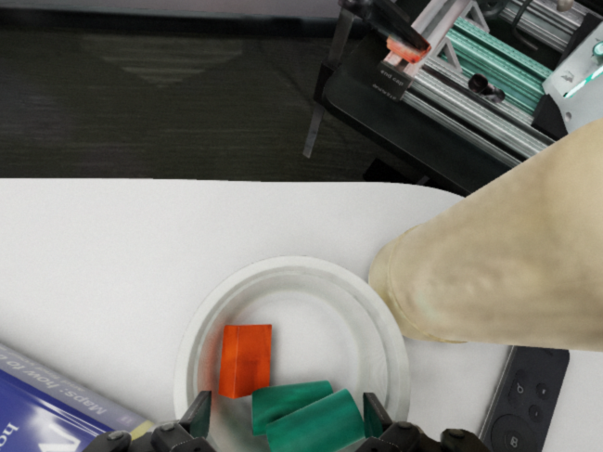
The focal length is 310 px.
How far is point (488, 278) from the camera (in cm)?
14.2
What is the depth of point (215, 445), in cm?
19.4
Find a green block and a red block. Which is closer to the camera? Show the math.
Green block: pixel (305, 437), depth ≈ 19.2 cm
Red block: pixel (245, 380), depth ≈ 22.5 cm
Depths: 19.2 < 22.5
Closer: green block
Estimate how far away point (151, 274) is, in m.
0.273
